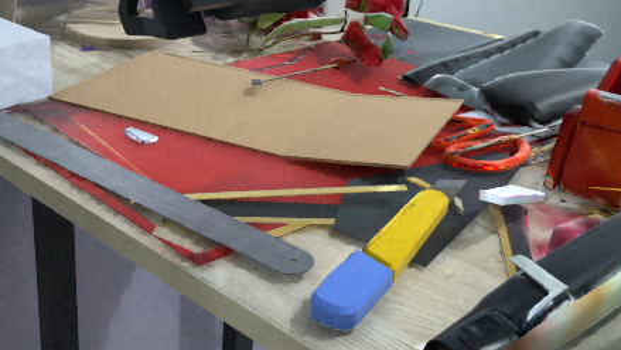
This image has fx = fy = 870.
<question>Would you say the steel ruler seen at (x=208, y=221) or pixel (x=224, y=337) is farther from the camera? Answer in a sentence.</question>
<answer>I'd go with pixel (x=224, y=337).</answer>
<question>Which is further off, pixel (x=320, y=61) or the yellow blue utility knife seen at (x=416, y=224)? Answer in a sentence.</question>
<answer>It would be pixel (x=320, y=61).</answer>
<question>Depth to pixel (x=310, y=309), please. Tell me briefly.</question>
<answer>Close to 0.478 metres.</answer>
